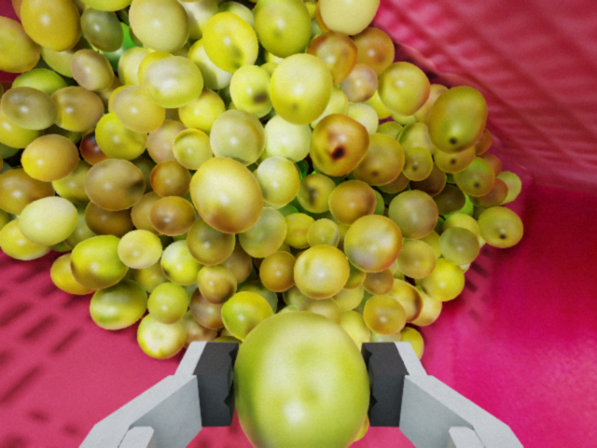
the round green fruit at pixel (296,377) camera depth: 7.8 centimeters
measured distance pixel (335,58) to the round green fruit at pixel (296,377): 20.5 centimeters
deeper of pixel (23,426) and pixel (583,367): pixel (583,367)
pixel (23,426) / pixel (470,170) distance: 36.4 centimeters
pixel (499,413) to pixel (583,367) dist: 6.7 centimeters
